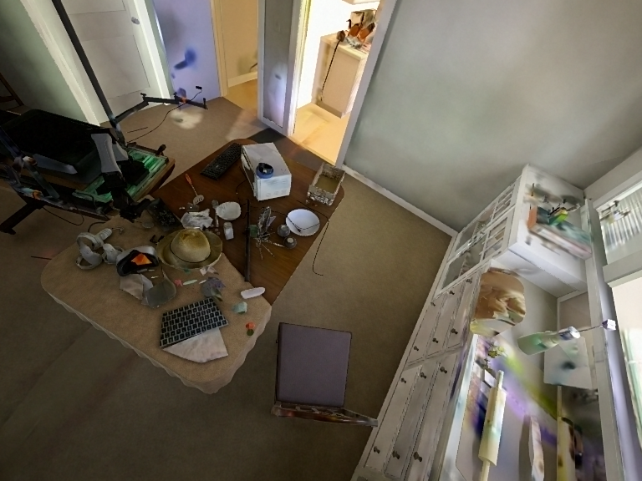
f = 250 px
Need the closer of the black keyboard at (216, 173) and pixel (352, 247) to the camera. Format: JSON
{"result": "black keyboard at (216, 173)"}

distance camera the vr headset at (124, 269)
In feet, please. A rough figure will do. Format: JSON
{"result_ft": 4}

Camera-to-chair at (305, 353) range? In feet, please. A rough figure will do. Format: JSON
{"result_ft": 5}

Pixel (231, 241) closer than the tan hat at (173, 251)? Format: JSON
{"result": false}

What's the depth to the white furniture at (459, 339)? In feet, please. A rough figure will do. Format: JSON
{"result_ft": 5}

